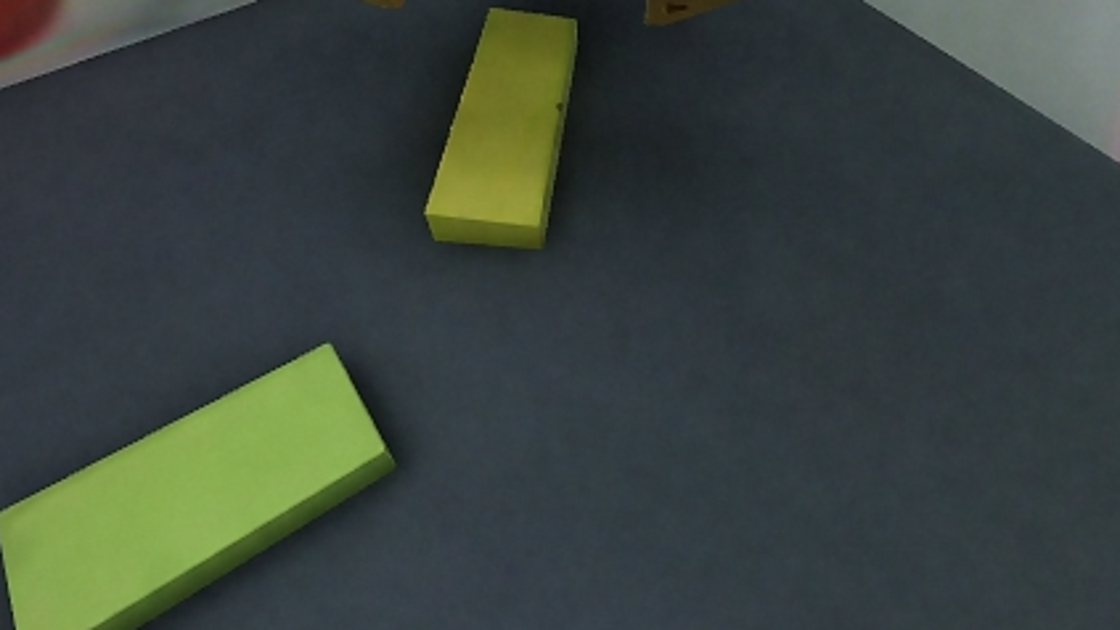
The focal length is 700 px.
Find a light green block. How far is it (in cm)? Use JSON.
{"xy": [62, 588], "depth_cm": 12.2}
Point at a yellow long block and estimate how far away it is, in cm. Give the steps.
Position in the image: (469, 202)
Endpoints: (453, 120), (561, 139)
Span in the image = sqrt((561 - 453)^2 + (139 - 120)^2) = 110 px
Actual span: about 3.2 cm
Depth = focal length * actual span / span in the image = 700 * 3.2 / 110 = 20.4 cm
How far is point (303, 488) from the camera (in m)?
0.136
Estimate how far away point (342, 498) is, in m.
0.146
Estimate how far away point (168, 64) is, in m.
0.225
